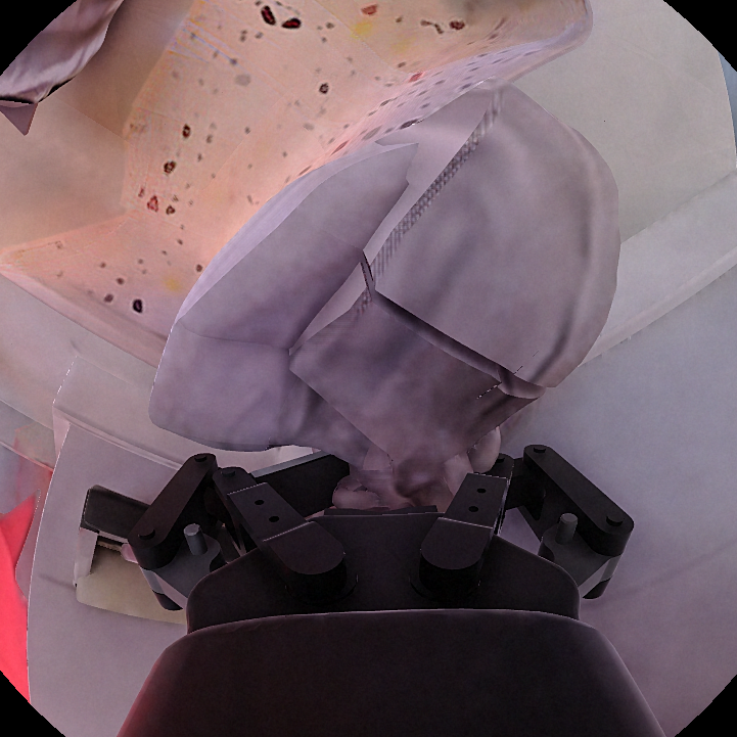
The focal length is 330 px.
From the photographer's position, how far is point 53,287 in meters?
0.136

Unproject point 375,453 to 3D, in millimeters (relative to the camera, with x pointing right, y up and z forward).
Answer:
(2, -29, 108)

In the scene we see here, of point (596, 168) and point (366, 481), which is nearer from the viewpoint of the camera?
point (596, 168)

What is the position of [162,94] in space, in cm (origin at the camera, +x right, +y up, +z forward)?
(-14.7, 19.6, 14.1)

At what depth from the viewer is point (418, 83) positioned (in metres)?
0.135

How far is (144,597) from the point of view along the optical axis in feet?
0.423

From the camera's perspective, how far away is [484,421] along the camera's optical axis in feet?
0.273

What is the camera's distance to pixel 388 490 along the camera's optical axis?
0.361ft

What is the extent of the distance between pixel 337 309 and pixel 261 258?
0.063 ft

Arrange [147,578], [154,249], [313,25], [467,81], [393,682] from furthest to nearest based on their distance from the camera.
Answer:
[154,249]
[313,25]
[467,81]
[147,578]
[393,682]

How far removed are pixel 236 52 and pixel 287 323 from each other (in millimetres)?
216

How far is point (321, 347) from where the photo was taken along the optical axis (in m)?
0.071

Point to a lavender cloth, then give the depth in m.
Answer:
(436, 324), 0.054 m

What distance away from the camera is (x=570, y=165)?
0.117 ft

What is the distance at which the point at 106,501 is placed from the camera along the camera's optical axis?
10.2cm

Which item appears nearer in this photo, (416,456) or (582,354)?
(582,354)

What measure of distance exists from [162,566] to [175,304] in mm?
204

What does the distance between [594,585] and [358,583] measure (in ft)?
0.201
